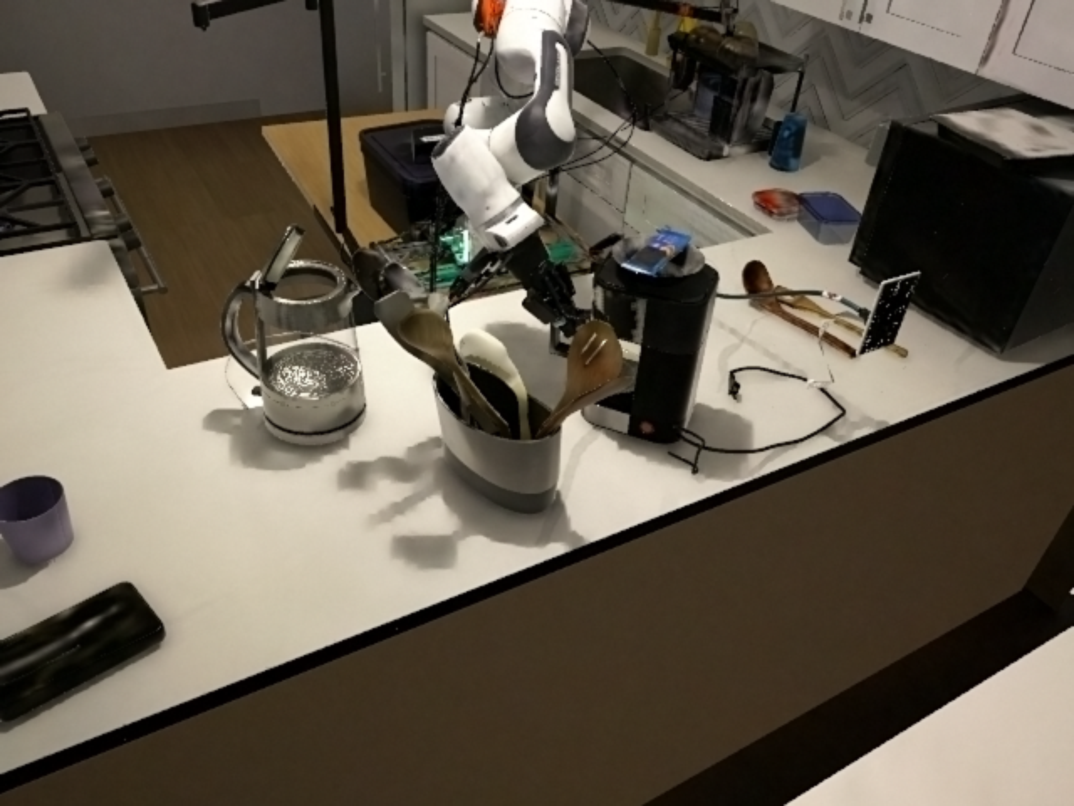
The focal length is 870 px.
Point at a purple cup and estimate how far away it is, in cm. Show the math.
Pixel: (32, 511)
Endpoints: (24, 477), (43, 562)
Size in pixels = sqrt((43 - 24)^2 + (562 - 477)^2) = 87 px
Actual size: about 11.0 cm
Distance = focal length * actual size / size in pixels = 870 * 11.0 / 87 = 110.0 cm
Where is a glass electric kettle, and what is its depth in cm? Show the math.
Pixel: (309, 319)
Endpoints: (243, 280), (365, 406)
Size in pixels = sqrt((365 - 243)^2 + (406 - 280)^2) = 175 px
Actual size: about 25.5 cm
Distance = focal length * actual size / size in pixels = 870 * 25.5 / 175 = 126.8 cm
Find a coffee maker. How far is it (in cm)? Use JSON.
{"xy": [672, 383], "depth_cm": 128.4}
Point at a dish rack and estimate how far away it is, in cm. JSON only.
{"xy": [685, 128], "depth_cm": 246.2}
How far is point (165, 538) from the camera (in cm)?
113.3
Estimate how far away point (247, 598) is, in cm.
106.5
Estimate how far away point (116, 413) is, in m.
1.325
